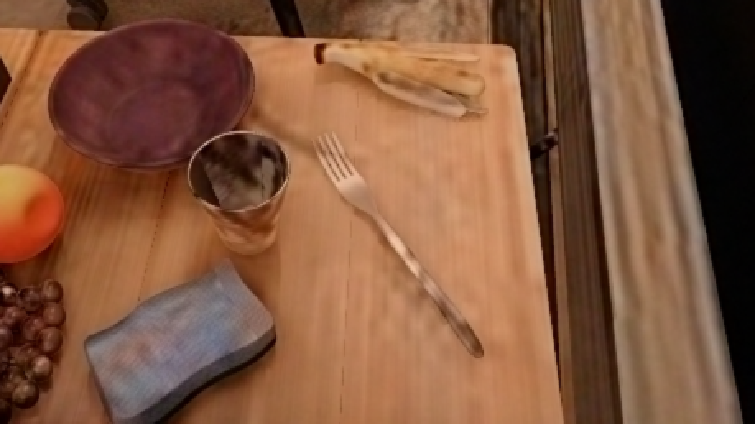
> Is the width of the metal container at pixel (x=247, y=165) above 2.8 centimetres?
Yes
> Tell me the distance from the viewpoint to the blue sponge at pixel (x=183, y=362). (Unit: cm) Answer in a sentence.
Its depth is about 46.4 centimetres.
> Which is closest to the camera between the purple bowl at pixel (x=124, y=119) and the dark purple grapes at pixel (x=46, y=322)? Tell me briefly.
The dark purple grapes, I think.
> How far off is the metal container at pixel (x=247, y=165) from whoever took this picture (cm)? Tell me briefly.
Maybe 53.8 centimetres.
